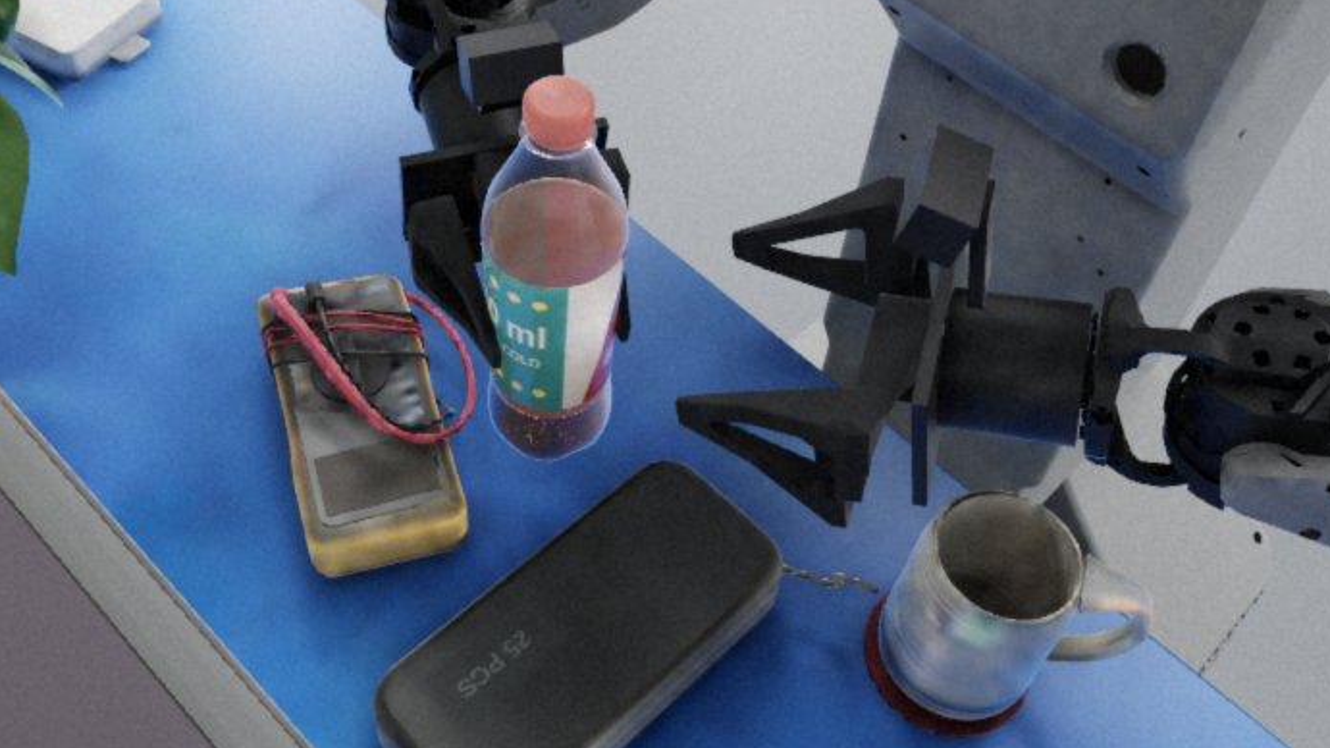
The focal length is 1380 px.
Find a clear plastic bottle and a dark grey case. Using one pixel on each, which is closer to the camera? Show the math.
Clear plastic bottle: pixel (565, 365), depth ≈ 62.9 cm
Dark grey case: pixel (654, 588), depth ≈ 70.2 cm
Comparison: 62.9 < 70.2
Closer: clear plastic bottle
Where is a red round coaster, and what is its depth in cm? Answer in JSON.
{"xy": [914, 710], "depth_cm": 71.1}
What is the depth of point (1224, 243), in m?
0.849
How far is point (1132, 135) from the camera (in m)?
0.604
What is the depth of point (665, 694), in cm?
68.0
